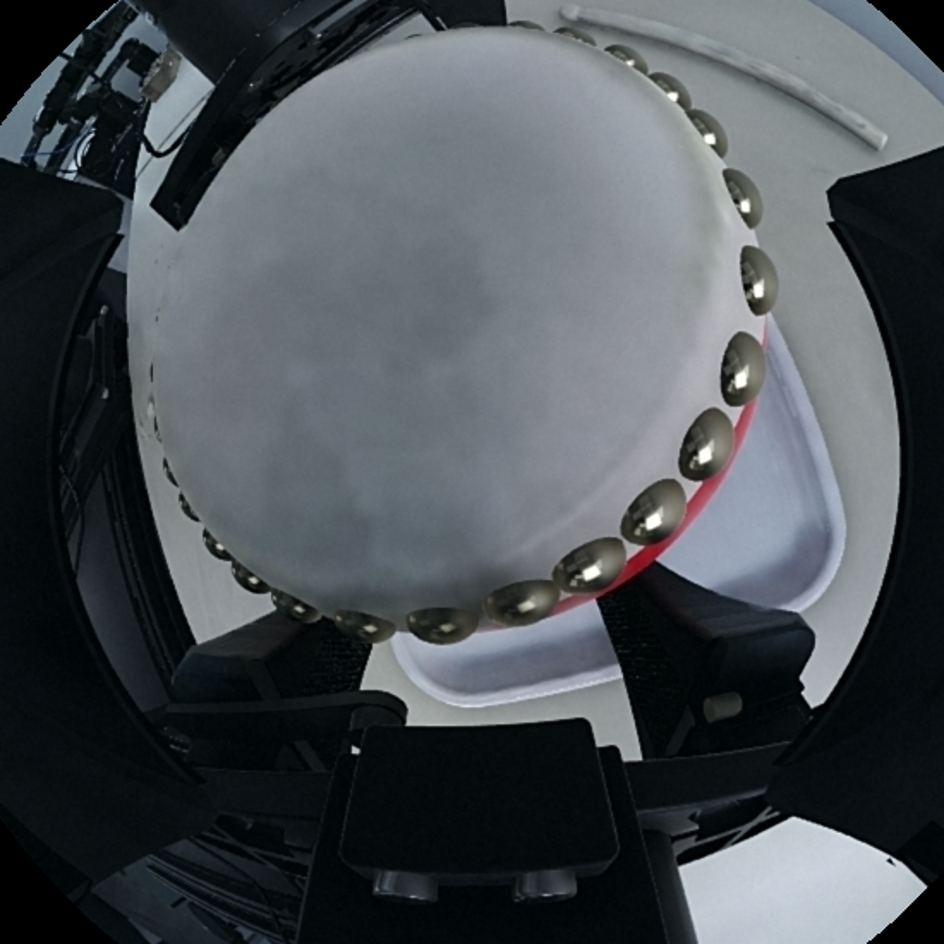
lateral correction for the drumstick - Right.
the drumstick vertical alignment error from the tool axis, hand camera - 28 cm up.
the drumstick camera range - 14 cm.
